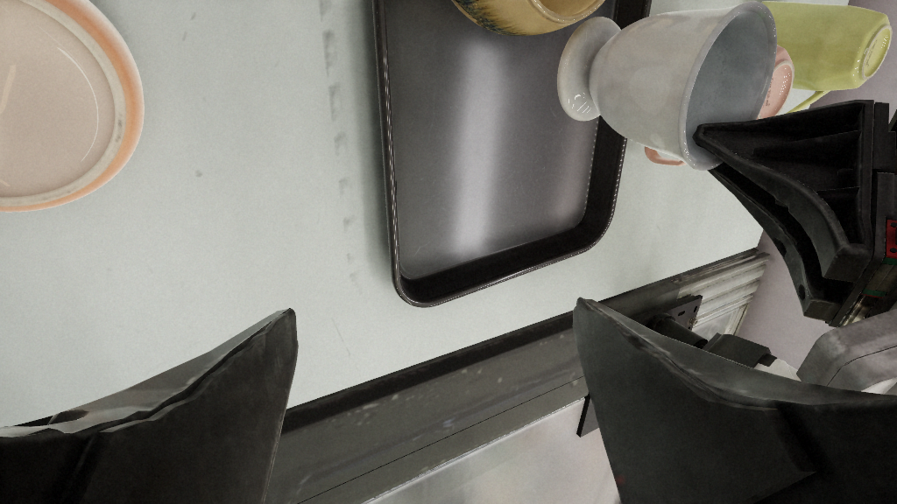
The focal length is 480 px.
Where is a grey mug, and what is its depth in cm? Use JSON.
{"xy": [699, 58], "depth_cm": 23.1}
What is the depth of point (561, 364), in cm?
57.5
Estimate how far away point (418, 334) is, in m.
0.428
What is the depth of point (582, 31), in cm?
30.3
